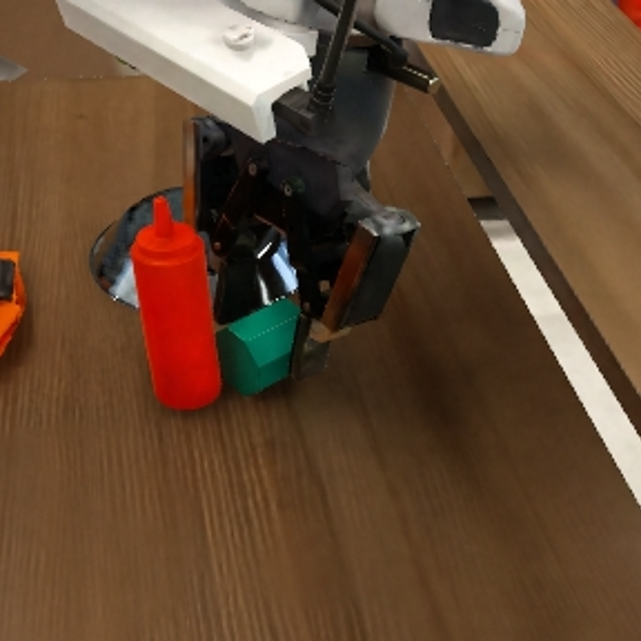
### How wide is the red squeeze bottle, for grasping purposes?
0.034 m

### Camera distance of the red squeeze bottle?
0.554 m

